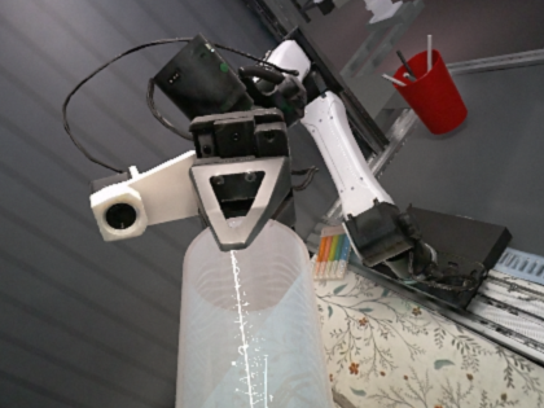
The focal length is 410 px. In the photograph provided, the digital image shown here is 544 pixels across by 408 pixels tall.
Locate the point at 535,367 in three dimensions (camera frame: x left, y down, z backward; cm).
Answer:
(-30.3, 18.8, -46.7)

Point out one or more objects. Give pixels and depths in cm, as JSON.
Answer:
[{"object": "red cup", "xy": [439, 93], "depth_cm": 77.3}]

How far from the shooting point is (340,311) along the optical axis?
2.352 ft

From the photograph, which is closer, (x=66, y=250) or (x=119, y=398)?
(x=66, y=250)

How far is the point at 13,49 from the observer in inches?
23.63

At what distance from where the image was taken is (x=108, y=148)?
684 mm

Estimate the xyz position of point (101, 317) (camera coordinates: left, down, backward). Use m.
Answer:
(0.306, 0.205, -0.724)

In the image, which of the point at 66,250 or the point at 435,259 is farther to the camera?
the point at 66,250

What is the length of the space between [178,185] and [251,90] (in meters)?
0.140

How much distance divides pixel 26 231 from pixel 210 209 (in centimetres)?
53.8

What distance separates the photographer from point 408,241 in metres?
0.546

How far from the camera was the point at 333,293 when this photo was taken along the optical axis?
755 millimetres

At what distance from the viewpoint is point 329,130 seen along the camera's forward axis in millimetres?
610

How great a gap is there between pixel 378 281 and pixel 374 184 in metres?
0.210

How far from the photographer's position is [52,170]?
650mm

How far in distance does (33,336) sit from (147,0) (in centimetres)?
59.0

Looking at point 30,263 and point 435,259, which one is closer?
point 435,259

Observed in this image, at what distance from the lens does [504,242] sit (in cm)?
58.3
